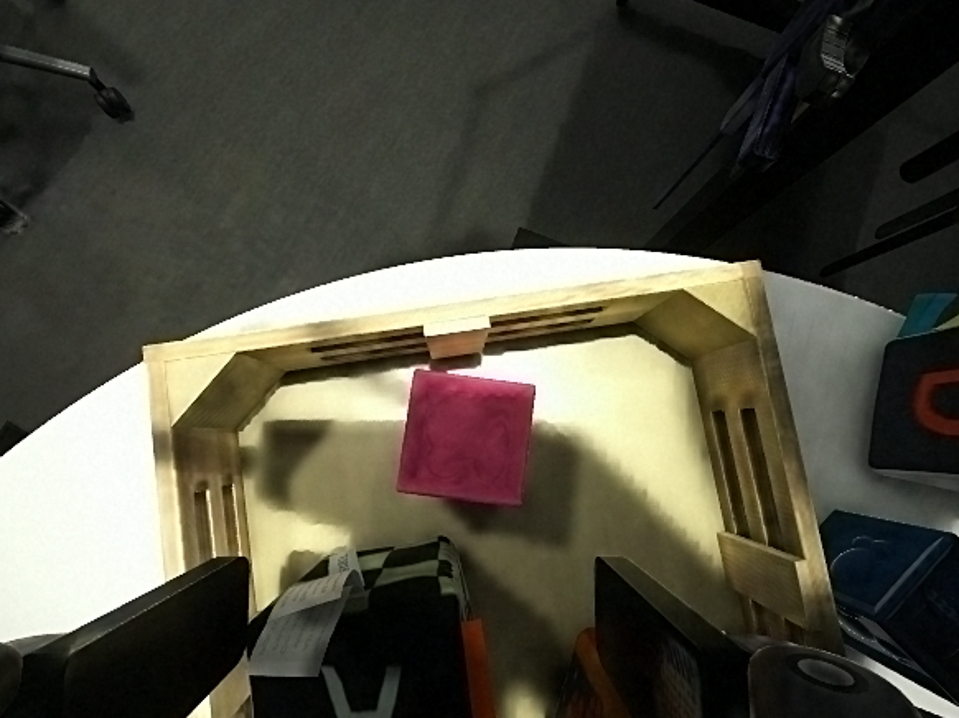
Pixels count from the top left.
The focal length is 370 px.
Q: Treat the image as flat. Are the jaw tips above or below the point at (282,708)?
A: above
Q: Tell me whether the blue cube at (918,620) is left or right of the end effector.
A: right
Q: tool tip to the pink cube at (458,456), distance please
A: 7cm
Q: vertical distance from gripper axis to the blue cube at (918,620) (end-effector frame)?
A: down 5cm
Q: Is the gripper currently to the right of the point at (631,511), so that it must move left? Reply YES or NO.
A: NO
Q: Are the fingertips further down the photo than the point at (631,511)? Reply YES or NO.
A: YES
